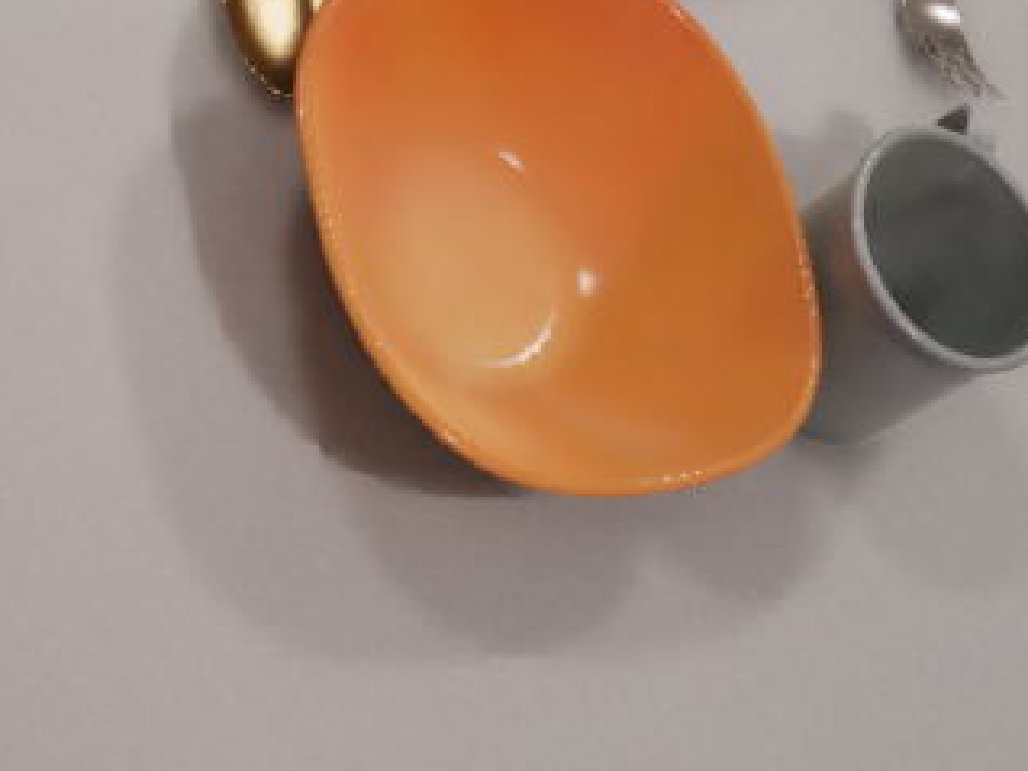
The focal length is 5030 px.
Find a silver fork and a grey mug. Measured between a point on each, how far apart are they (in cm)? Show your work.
Silver fork: at (939, 17), depth ≈ 183.0 cm
Grey mug: at (958, 266), depth ≈ 173.4 cm
Difference across the image ≈ 9.1 cm
Depth difference = 183.0 − 173.4 = 9.6 cm
Total distance = √(difference across the image² + depth difference²) = √(9.1² + 9.6²) = 13.2 cm
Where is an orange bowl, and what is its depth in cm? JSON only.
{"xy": [497, 295], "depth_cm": 165.9}
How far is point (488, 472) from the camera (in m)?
1.63
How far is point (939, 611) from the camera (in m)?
1.72
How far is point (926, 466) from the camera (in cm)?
174.7
